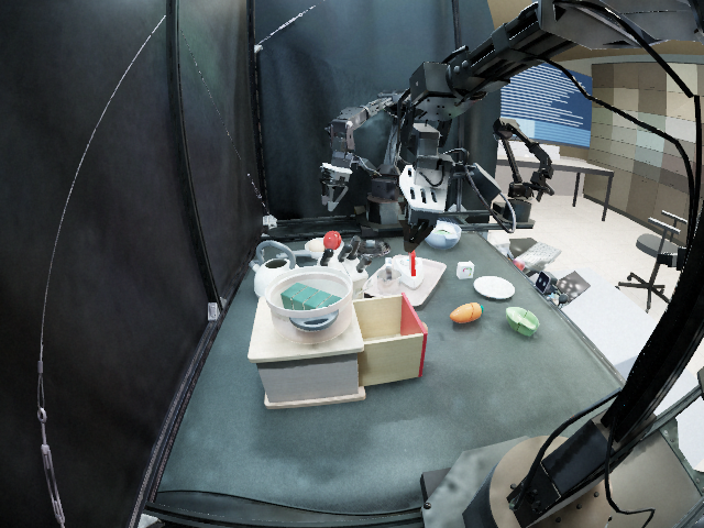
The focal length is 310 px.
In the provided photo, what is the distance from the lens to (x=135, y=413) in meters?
0.301

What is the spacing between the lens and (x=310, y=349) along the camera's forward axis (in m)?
0.373

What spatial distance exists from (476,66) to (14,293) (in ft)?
1.438

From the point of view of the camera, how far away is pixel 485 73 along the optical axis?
212mm

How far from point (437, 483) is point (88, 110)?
572mm

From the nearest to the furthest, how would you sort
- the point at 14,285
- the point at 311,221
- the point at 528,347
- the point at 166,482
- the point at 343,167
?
the point at 14,285, the point at 166,482, the point at 528,347, the point at 343,167, the point at 311,221

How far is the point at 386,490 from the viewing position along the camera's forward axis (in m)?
0.290

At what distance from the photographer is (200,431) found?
0.362 meters

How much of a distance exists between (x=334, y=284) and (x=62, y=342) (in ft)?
1.193

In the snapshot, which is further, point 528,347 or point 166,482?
point 528,347

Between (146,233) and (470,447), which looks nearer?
(470,447)

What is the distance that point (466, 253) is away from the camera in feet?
2.814

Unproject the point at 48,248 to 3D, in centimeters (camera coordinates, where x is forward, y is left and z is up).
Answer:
(19.5, 29.3, 1.5)

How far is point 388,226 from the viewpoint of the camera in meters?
0.965

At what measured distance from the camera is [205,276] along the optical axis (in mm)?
566

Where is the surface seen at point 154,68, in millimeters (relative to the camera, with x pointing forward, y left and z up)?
(356, 320, 317)

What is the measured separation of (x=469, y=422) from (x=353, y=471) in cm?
17.1

